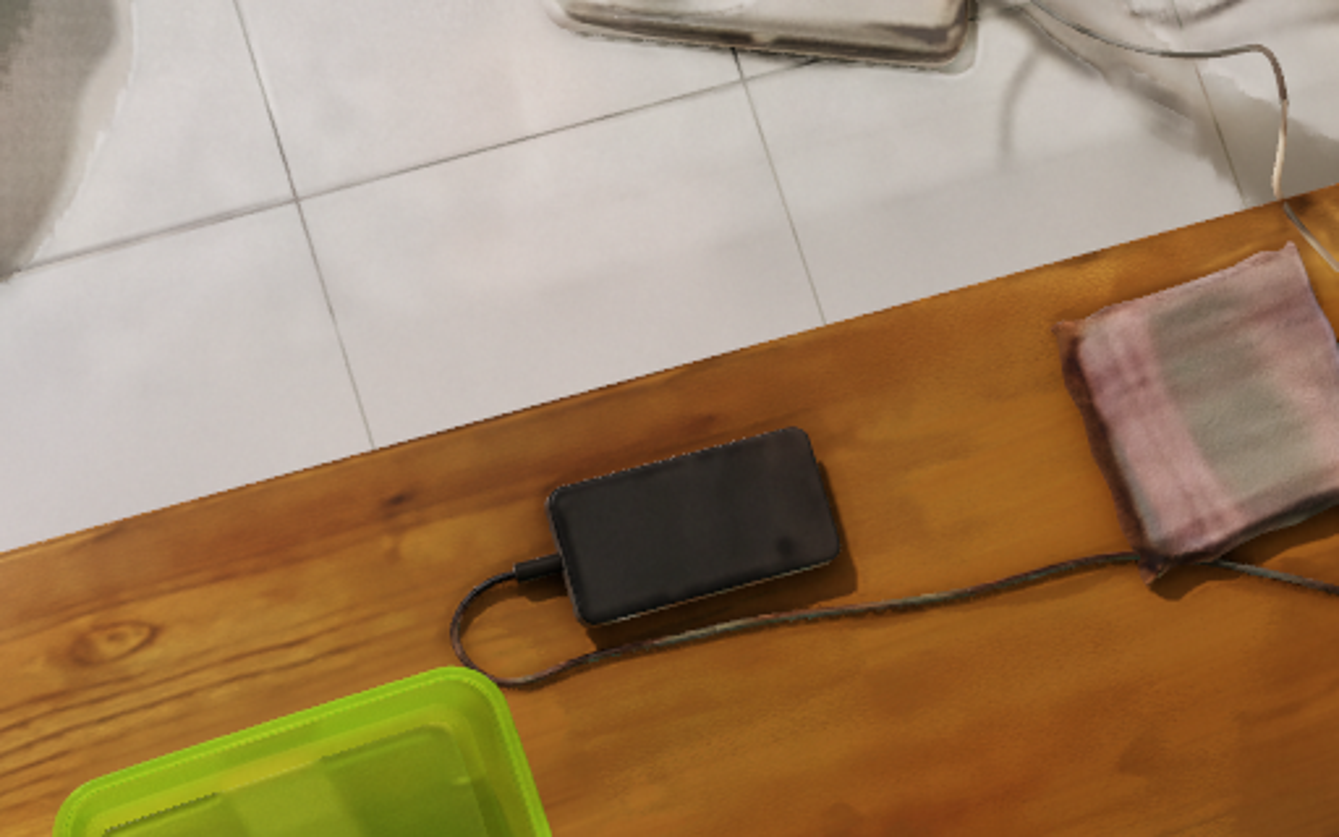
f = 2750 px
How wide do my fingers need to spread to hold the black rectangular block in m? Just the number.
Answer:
0.08
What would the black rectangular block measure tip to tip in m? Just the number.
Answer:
0.18
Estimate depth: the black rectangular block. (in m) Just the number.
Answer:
1.50
